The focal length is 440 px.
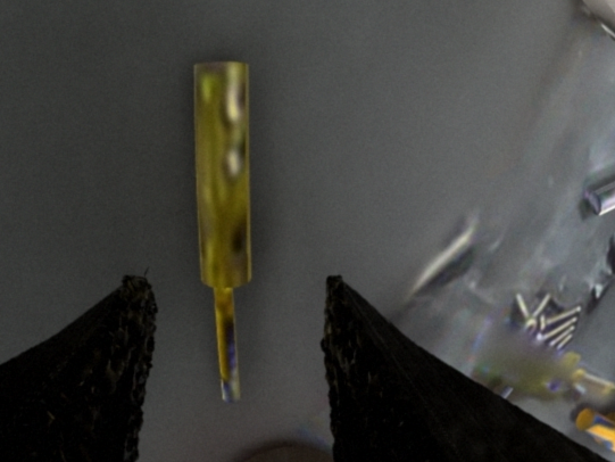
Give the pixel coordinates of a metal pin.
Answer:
(609, 196)

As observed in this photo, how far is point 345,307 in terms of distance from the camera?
0.281 feet

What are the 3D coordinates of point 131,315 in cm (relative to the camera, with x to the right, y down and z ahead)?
(-3.6, 1.8, 8.3)

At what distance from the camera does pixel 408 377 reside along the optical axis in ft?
0.197

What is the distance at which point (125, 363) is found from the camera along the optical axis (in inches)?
3.09

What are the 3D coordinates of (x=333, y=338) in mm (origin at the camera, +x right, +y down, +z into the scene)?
(6, 23, 93)

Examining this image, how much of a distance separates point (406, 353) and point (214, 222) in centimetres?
7.4

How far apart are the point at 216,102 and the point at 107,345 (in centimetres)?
7.2

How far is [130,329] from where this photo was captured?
0.084m

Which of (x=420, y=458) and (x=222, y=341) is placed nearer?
(x=420, y=458)

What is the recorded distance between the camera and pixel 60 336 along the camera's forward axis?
6.3 cm

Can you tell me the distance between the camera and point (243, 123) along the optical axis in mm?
120

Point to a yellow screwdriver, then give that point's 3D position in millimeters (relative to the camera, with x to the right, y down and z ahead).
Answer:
[227,182], at (-22, -14, 121)

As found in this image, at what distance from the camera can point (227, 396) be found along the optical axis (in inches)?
5.68

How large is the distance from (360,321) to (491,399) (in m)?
0.030

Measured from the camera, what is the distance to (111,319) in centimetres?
7.3

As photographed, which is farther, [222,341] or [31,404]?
[222,341]
